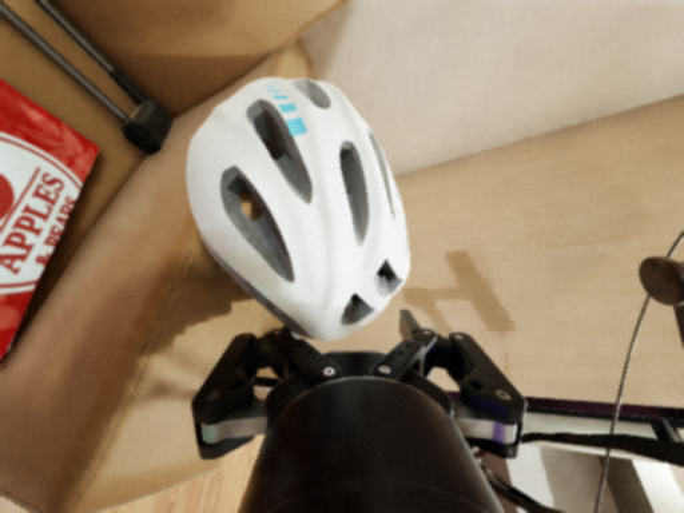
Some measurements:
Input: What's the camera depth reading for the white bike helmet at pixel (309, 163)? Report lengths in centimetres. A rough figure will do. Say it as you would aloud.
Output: Twelve centimetres
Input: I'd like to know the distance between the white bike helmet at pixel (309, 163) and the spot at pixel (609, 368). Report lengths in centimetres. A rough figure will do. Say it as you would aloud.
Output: Sixty-four centimetres
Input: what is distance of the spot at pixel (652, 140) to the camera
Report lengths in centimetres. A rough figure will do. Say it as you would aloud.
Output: Fifty-five centimetres
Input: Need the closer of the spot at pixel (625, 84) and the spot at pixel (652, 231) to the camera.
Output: The spot at pixel (652, 231)
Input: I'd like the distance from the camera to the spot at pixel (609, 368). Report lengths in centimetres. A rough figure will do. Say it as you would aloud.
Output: Forty-one centimetres
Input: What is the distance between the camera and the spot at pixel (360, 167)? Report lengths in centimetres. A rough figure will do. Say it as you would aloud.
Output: Fourteen centimetres
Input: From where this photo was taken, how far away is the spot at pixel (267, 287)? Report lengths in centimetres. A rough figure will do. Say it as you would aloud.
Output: Twelve centimetres
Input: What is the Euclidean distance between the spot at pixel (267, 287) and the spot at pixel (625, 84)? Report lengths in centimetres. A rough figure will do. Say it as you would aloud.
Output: Ninety-seven centimetres
